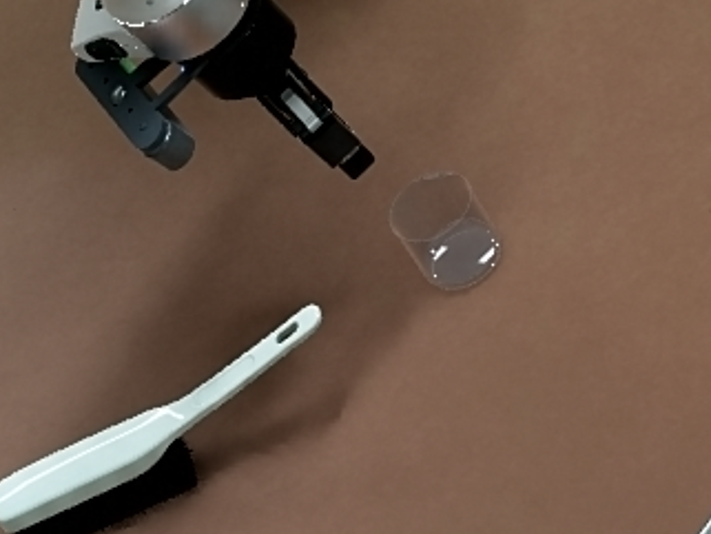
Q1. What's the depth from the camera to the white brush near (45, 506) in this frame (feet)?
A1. 11.1

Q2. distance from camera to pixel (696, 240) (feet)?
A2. 11.0

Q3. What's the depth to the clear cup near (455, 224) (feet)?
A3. 11.0

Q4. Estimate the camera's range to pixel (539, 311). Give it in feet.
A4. 11.0

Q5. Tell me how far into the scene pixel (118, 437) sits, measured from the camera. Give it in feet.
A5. 11.1

